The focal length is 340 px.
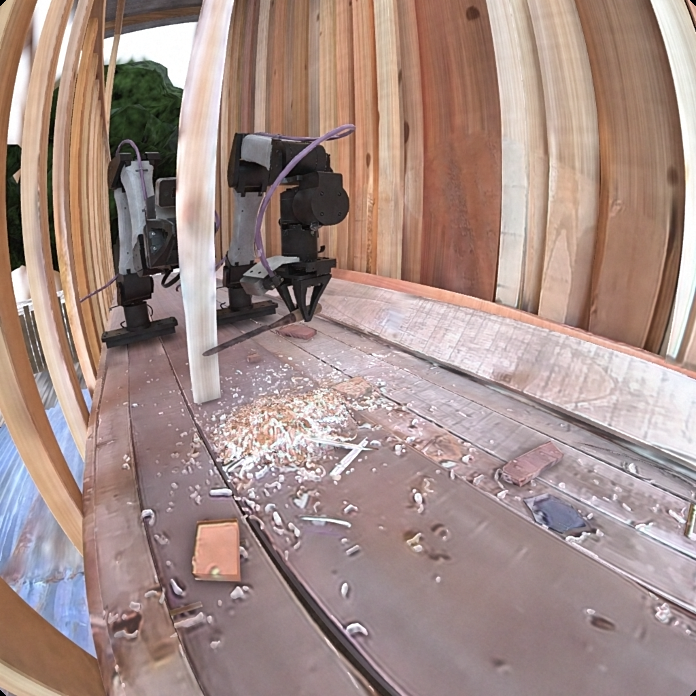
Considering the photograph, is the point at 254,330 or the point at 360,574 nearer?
the point at 360,574

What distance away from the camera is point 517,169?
0.502 m

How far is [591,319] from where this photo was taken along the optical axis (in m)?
0.457

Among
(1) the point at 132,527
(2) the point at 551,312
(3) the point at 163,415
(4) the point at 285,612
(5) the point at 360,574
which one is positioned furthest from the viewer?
(2) the point at 551,312

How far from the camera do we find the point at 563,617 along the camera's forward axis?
0.496ft

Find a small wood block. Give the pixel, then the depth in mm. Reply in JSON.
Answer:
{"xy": [215, 539], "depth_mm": 226}

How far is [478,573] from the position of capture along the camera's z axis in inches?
8.12

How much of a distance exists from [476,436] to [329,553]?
0.782 feet

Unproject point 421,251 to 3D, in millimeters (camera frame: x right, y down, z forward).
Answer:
(171, -223, 746)

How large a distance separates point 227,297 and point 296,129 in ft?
2.309

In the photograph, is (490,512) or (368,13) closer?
(490,512)

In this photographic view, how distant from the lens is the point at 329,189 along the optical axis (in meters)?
0.393

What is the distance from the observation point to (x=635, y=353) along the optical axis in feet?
1.279

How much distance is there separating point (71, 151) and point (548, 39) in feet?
3.409

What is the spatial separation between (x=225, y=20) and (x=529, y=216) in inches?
22.68

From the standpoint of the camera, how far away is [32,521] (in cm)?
68.3

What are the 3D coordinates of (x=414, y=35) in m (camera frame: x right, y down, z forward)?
(0.166, -0.785, 0.573)

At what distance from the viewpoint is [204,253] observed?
386 mm
